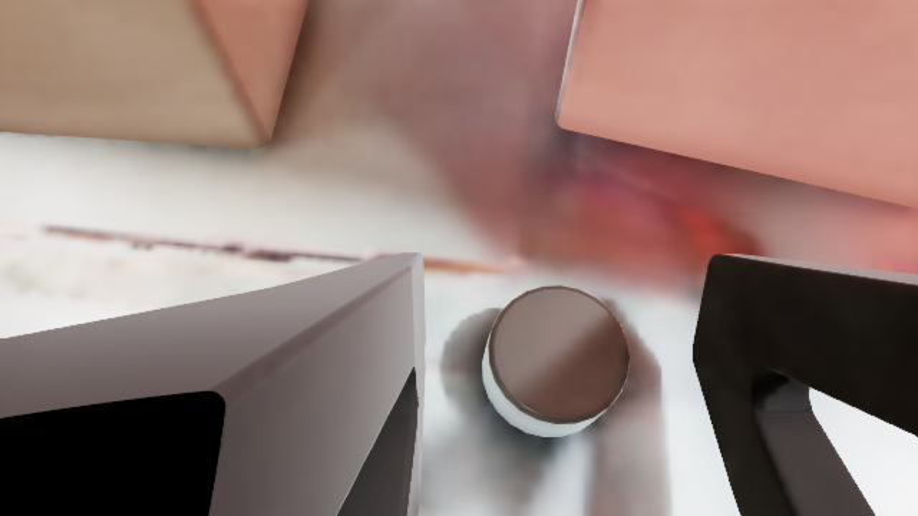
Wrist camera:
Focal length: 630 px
Query: fingertips—the surface at (697, 58) distance?
[A] 35 millimetres
[B] 16 millimetres
[C] 8 millimetres
[D] 4 millimetres
Result: A
Query: What's the camera depth reading for the surface at (268, 128)?
[A] 54 millimetres
[B] 95 millimetres
Result: B
Query: Is the gripper pointing at the surface at (268, 128) tightly enough, meaning within 20 millimetres?
[A] No
[B] Yes
Result: A
Query: how far do the fingers have to go forward to get to the surface at (825, 72)
In mm, please.
Result: 11 millimetres.
Query: From the wrist camera, does the surface at (825, 72) show up left or right of the gripper?
[A] left
[B] right
Result: B
